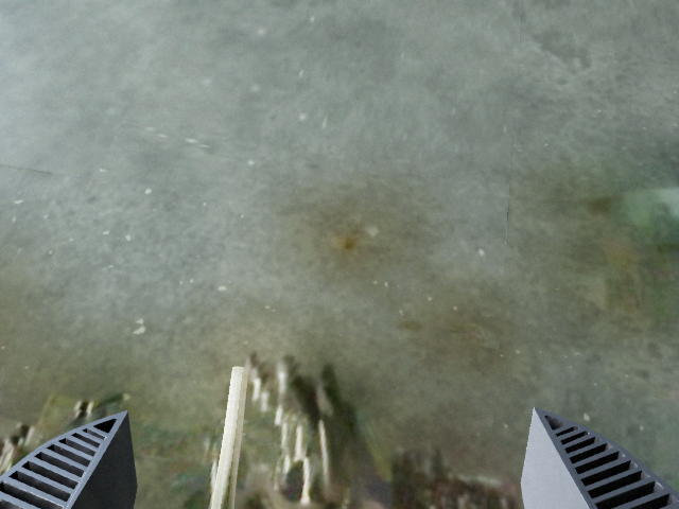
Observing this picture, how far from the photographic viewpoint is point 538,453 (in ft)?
0.479

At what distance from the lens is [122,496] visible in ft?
0.486

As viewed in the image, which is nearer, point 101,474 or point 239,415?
point 101,474

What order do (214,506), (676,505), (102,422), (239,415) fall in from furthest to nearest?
1. (239,415)
2. (214,506)
3. (102,422)
4. (676,505)

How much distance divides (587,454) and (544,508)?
0.017 m

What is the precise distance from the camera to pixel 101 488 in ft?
0.444

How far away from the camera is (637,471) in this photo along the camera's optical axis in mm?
130

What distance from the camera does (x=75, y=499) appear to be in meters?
0.124

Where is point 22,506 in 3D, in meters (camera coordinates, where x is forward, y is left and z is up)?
(0.122, 0.061, -0.048)

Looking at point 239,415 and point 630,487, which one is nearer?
point 630,487

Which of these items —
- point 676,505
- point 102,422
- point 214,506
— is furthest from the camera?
point 214,506

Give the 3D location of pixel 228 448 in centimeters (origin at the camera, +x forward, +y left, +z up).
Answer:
(28.1, 4.9, -8.5)

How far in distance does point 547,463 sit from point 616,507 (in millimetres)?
20

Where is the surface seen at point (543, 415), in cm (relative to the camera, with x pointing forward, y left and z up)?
(14.7, -4.7, -3.7)

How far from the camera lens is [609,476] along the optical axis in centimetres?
13.2

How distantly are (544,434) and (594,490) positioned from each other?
18 mm

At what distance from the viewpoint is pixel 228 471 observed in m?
0.275

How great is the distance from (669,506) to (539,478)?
30mm

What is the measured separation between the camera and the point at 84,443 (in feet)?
0.455

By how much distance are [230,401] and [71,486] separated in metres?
0.164

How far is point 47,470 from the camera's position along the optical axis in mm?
132
